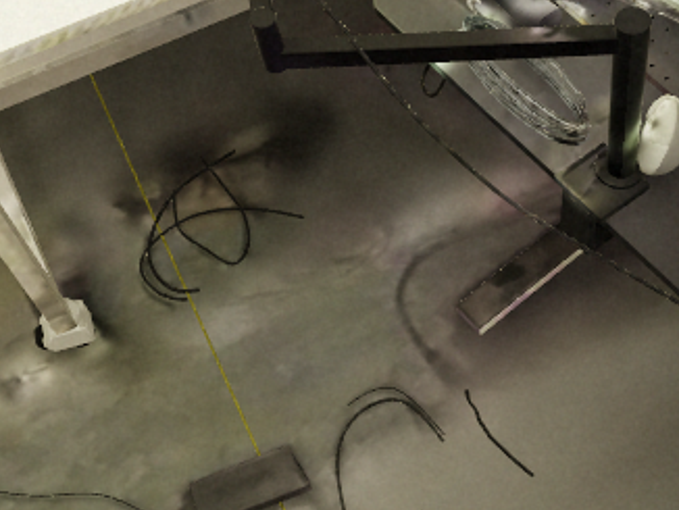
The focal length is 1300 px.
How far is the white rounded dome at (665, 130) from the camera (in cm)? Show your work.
Actual span: about 8.2 cm
Edges: (665, 96), (665, 172)
Span in pixels = 172 - 96 = 76 px
Distance = focal length * actual span / span in pixels = 1300 * 8.2 / 76 = 140.3 cm
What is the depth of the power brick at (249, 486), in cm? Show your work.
Actual span: about 18.4 cm
Edges: (196, 507), (301, 466)
Span in pixels = sqrt((301 - 196)^2 + (507 - 466)^2) = 113 px
Distance = focal length * actual span / span in pixels = 1300 * 18.4 / 113 = 211.7 cm
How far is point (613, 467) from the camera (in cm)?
219.4
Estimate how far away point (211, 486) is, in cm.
215.0
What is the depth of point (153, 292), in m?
2.330
